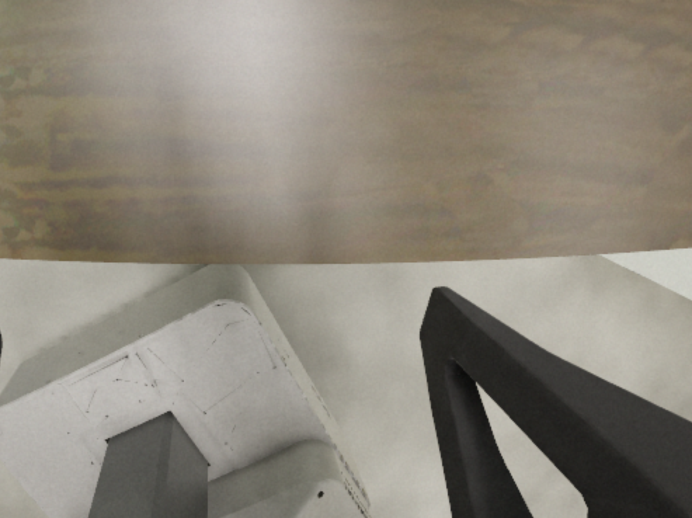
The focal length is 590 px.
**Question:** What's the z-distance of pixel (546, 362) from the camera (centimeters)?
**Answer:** 8.7 cm

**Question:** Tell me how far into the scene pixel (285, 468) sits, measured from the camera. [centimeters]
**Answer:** 86.1 cm

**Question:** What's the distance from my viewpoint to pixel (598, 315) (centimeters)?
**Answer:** 128.2 cm

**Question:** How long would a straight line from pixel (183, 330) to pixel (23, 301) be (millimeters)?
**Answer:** 410 mm

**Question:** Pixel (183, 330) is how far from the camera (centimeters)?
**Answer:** 81.6 cm

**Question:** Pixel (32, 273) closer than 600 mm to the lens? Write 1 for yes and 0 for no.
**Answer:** 0

